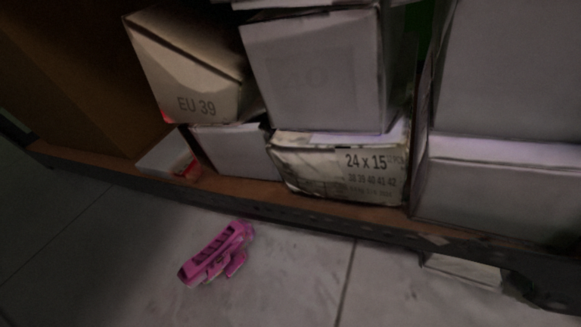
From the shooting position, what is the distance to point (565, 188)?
0.138 meters

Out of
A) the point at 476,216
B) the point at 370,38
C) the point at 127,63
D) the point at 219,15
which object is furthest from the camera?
the point at 127,63

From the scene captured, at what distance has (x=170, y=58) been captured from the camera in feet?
0.658

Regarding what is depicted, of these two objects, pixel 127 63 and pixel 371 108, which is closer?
pixel 371 108

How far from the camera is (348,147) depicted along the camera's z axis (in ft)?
0.608

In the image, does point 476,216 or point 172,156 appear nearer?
point 476,216

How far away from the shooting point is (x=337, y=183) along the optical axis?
0.222m

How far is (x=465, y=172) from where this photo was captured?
0.512ft

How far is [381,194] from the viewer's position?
0.216 m

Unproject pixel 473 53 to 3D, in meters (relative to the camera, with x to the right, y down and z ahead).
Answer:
(0.099, -0.059, 0.122)

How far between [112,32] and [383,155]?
0.441 metres

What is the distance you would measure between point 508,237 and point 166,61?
0.329 m

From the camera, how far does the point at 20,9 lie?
10.55 inches

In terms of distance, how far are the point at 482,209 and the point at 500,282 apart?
0.318 ft

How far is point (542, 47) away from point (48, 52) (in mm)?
483

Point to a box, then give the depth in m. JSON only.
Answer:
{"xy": [521, 206], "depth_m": 0.158}

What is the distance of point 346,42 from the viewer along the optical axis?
14.1cm

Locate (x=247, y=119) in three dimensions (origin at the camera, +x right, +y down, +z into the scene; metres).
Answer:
(-0.048, -0.049, 0.251)
